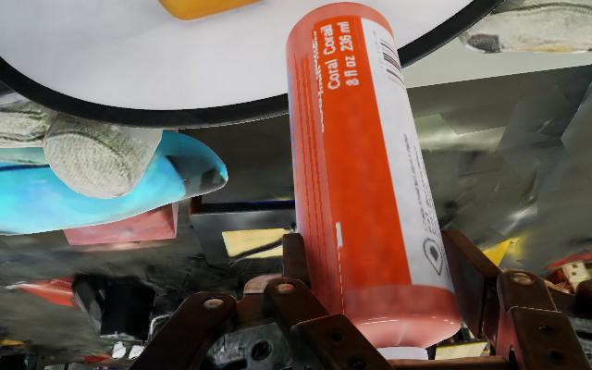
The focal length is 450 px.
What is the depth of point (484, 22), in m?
0.622
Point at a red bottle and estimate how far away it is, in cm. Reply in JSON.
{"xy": [335, 93], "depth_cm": 17.0}
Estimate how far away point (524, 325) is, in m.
0.095
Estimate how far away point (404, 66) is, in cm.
55.0
